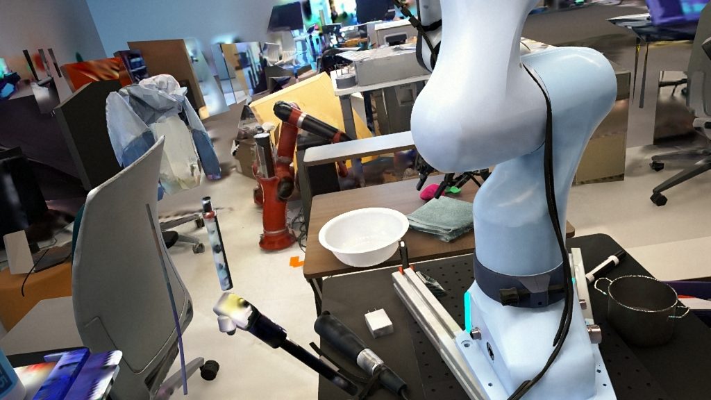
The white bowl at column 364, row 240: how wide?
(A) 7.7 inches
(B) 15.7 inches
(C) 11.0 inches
(A)
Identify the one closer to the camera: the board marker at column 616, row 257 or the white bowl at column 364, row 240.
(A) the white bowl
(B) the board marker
(B)
